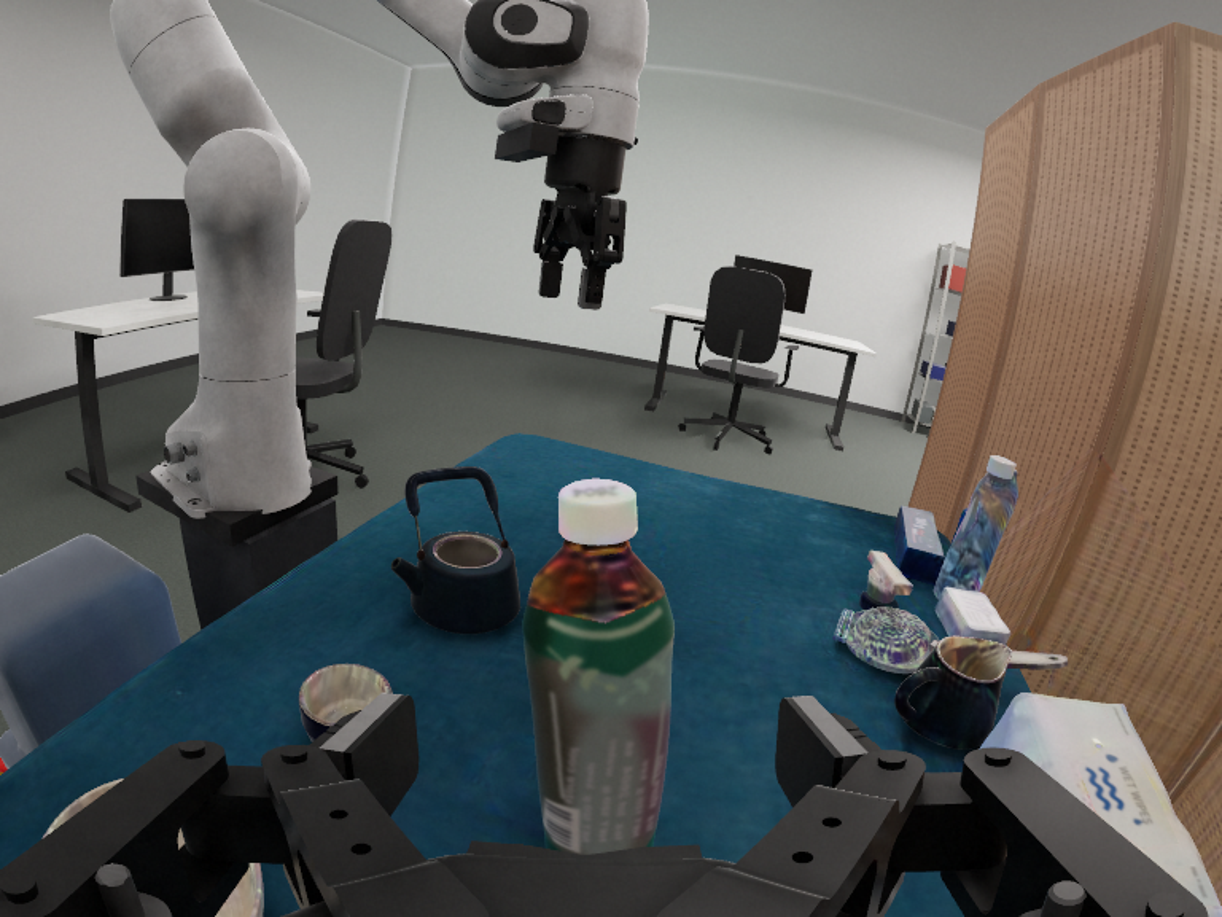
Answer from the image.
Q1. Between the clear round dish near (890, 632) and the black pitcher near (966, 704), what's the distance?
A1. Close to 118 mm.

Q2. Between the clear bottle near (1000, 508) and the bottle near (578, 726), what's the distance?
A2. Close to 558 mm.

Q3. How far off is the clear bottle near (1000, 508) from whoever took this picture?
A3. It's roughly 566 mm from the lens.

Q4. Camera-to-black teapot near (484, 577) range?
A4. 466 mm, roughly.

Q5. Width across the black teapot near (484, 577), please.
A5. Just about 100 mm.

